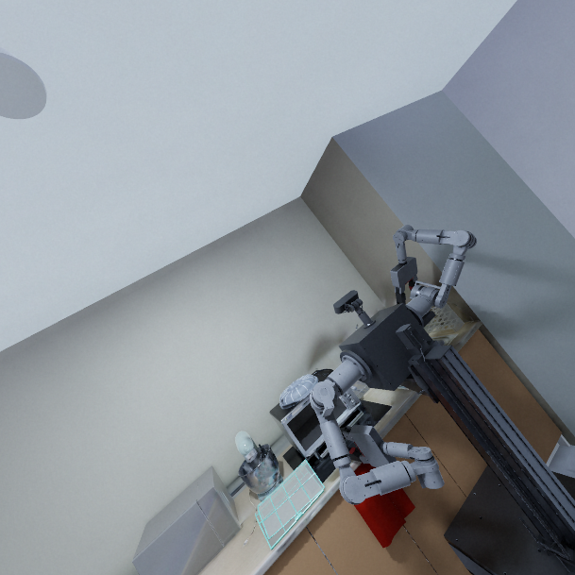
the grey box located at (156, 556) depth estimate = 3.7 ft
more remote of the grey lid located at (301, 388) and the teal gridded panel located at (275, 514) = the grey lid
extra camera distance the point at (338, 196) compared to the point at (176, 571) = 3.0 ft
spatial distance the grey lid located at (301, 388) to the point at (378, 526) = 2.2 ft
